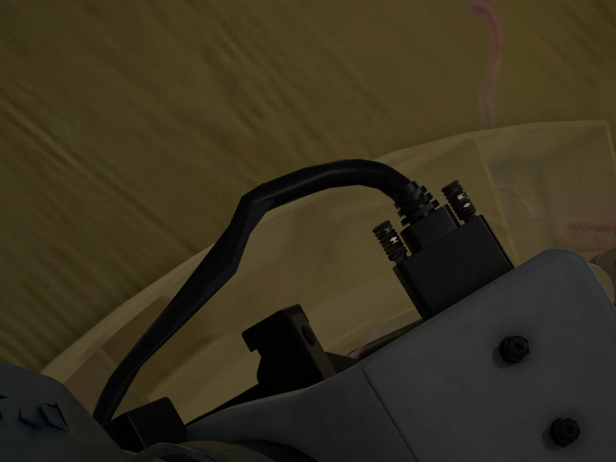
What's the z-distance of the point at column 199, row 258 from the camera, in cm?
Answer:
Depth: 63.8 centimeters.
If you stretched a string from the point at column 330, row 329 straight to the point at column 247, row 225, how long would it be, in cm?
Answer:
approx 25.5 centimeters
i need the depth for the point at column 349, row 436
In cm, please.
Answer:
Maybe 44.8 centimeters.
